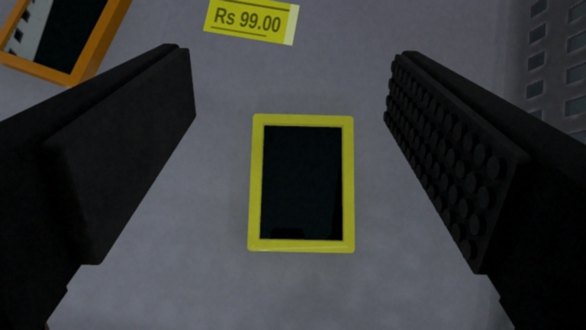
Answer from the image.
Input: If I'm looking through this camera, how far away is the yellow mirror near [321, 183]?
Output: 141 millimeters
Input: Between the point at [105, 319] and the point at [391, 25], what's closest to the camera?
Output: The point at [105, 319]
Input: Work out how far the point at [144, 87] is from the camera's viewpoint.
Output: 70 millimeters
Input: Work out how far the point at [27, 34] is from the camera's viewpoint.
Output: 151 millimeters
Input: From the camera, how far is the point at [204, 82]?
Output: 157 millimeters
Input: Estimate the camera's range to the point at [108, 257].
Output: 143 millimeters
Input: what depth is the point at [297, 27] at
Output: 162 millimeters
